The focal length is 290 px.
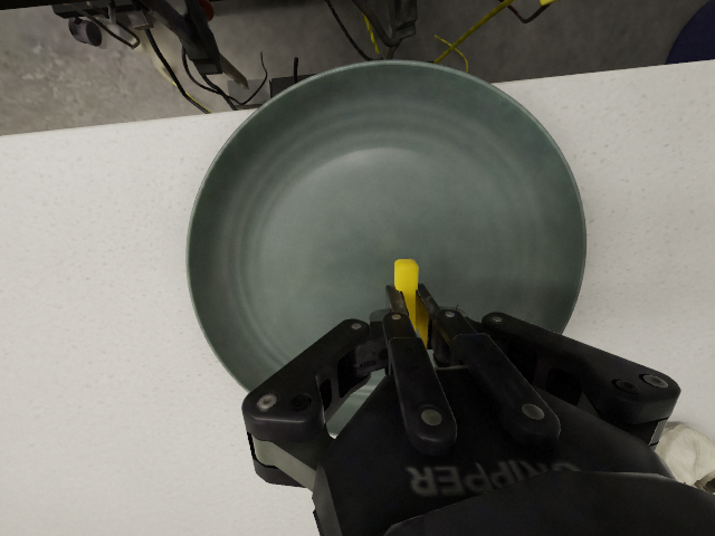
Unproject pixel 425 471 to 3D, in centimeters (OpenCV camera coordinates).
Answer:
(1.5, 4.6, 6.4)

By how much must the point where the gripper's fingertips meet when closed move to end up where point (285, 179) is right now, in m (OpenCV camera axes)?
(-0.075, -0.077, 0.016)

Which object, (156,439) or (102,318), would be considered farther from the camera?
(156,439)

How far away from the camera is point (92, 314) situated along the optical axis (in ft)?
0.727

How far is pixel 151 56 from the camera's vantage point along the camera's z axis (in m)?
0.890

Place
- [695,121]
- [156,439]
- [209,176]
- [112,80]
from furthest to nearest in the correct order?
[112,80]
[156,439]
[695,121]
[209,176]

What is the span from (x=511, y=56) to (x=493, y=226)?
104.2 centimetres

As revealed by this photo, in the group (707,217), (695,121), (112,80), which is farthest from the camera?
(112,80)

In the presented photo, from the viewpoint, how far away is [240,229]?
19.4 centimetres

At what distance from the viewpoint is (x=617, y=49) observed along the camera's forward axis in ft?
3.011

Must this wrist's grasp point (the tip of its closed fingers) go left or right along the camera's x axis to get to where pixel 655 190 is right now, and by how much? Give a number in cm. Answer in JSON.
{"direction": "right", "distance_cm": 18.4}

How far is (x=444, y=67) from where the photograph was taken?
0.469 ft

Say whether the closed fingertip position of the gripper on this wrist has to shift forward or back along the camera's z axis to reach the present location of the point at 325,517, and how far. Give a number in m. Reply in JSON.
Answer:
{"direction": "back", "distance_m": 0.112}

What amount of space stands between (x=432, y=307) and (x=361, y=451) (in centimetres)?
8.1

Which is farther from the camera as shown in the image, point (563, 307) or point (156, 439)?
point (156, 439)

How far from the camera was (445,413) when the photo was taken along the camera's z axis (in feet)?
0.234

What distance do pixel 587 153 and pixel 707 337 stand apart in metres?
0.204

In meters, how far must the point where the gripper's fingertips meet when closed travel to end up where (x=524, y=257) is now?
0.101

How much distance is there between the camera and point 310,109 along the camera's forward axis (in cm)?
16.4

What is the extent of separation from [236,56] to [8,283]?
968mm

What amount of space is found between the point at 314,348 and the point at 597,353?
3.84 inches

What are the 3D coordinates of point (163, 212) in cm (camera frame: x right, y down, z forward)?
(-13.5, -3.8, 19.9)

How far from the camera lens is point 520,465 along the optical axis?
0.065 metres

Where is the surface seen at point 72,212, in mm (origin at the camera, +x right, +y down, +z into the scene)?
(-197, -38, 197)

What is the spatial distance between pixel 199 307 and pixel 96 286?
9.9 centimetres

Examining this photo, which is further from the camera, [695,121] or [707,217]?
[707,217]

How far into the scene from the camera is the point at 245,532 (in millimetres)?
305
